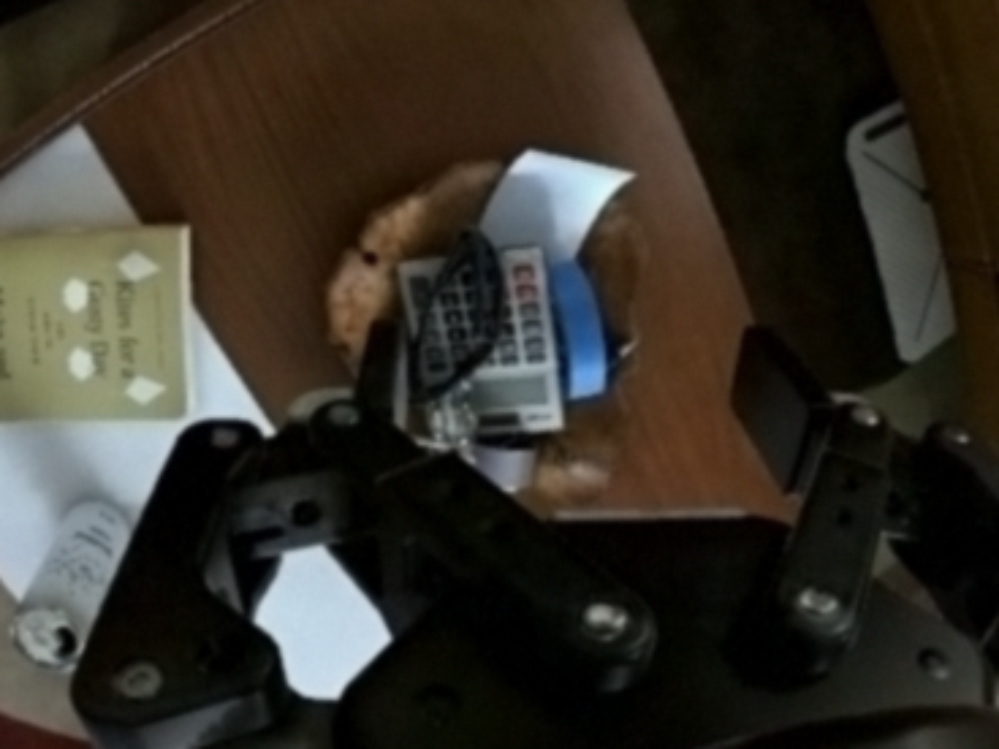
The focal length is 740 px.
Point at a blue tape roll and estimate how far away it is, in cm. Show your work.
Position in the image: (563, 278)
Endpoints: (570, 257), (585, 396)
Size in the image = √((585 - 570)² + (396 - 257)²) = 140 px
Actual size ≈ 9.5 cm
Distance from the camera = focal length · actual size / size in the image = 740 · 9.5 / 140 = 50.2 cm
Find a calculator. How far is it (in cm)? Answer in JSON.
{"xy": [522, 400], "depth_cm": 54.1}
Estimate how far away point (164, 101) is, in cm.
46.5
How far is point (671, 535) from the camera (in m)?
0.095
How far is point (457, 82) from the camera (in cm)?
50.0
